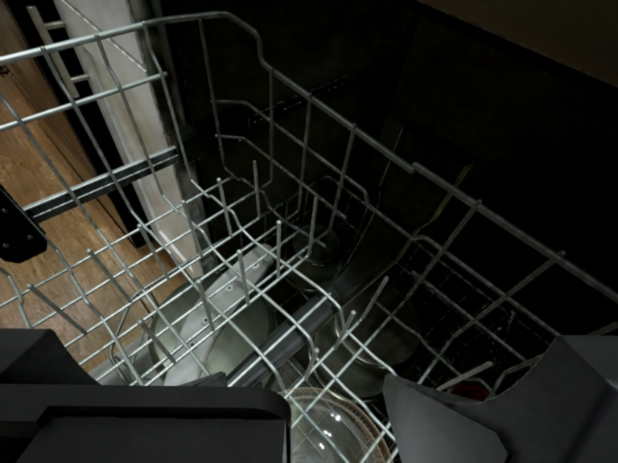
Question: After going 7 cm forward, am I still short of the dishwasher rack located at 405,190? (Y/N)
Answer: Y.

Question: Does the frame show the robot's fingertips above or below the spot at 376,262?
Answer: Below.

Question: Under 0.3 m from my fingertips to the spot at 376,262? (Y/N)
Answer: Y.

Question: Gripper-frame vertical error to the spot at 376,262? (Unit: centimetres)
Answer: 4.7 cm down.

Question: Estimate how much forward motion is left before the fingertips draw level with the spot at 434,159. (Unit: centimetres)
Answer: 14.1 cm.

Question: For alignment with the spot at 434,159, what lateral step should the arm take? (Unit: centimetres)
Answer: 9.7 cm right.

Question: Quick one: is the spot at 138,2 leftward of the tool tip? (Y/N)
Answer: Y.

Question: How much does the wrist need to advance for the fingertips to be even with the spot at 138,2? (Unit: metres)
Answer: 0.271 m.

